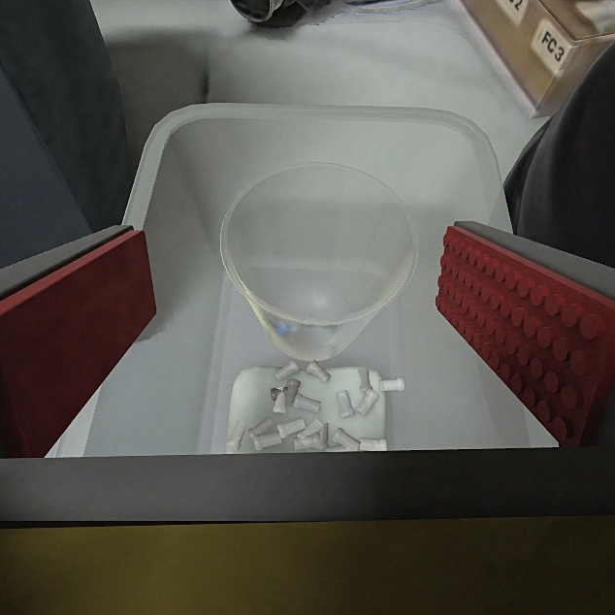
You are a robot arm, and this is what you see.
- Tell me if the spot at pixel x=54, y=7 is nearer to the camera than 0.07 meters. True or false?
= false
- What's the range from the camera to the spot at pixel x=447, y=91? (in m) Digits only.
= 0.277
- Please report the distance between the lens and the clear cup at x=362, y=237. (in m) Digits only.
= 0.170
